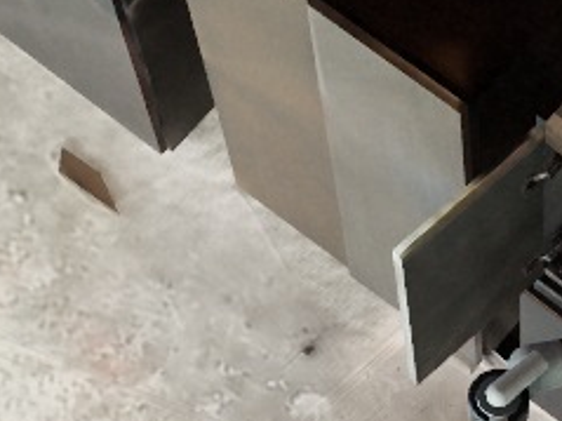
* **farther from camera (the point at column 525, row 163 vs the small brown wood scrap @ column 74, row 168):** The small brown wood scrap @ column 74, row 168
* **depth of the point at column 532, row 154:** 3.69 metres
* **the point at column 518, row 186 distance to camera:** 3.76 metres
